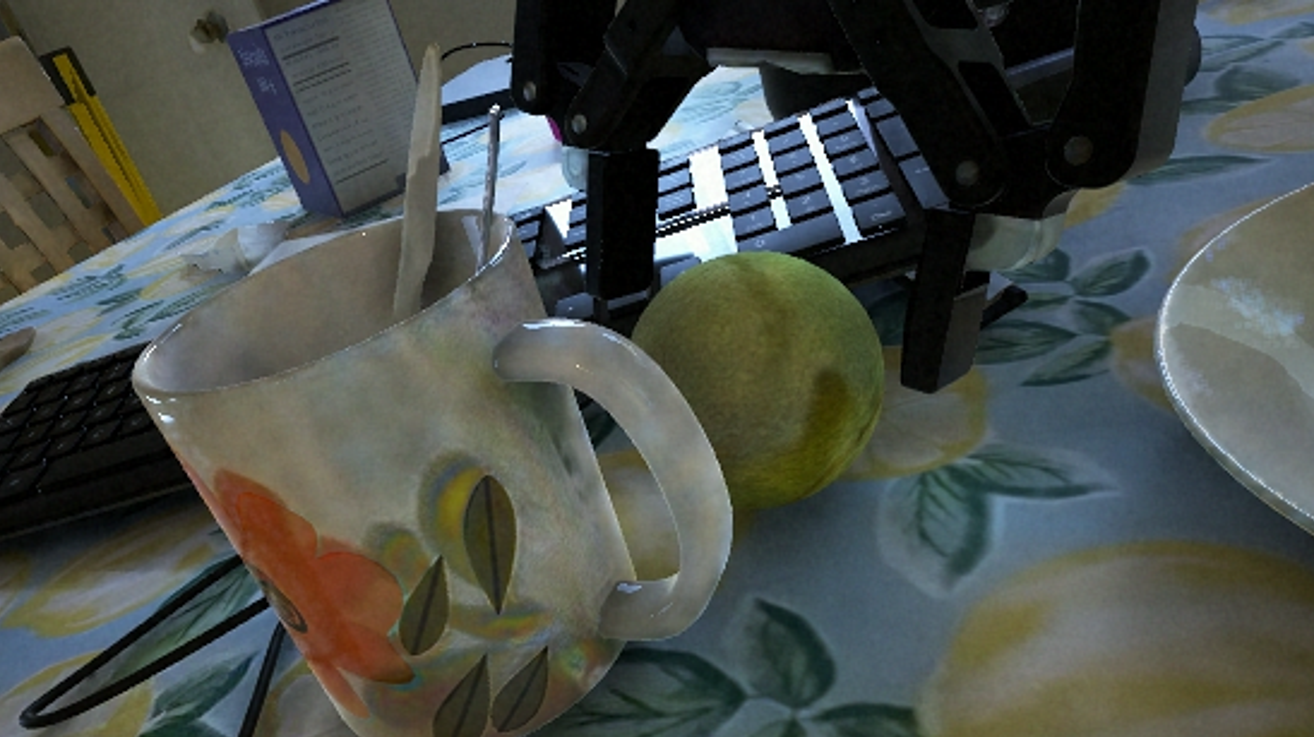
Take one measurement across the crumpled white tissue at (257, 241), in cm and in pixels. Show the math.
Actual span ≈ 7.3 cm
Opposite edges: (199, 268), (290, 227)
Span in pixels = √((290 - 199)² + (268 - 227)²) = 100 px
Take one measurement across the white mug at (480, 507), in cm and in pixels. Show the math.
Actual span ≈ 12.4 cm
Opposite edges: (314, 245), (594, 686)
Span in pixels = √((594 - 314)² + (686 - 245)²) = 522 px
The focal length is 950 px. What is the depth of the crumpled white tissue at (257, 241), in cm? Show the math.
Distance from the camera = focal length × actual span / span in pixels = 950 × 7.3 / 100 = 69.3 cm
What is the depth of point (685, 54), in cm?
22.3
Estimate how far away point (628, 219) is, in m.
0.249
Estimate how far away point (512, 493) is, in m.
0.185
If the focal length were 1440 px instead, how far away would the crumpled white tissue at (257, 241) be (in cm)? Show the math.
Distance from the camera = focal length × actual span / span in pixels = 1440 × 7.3 / 100 = 105.1 cm
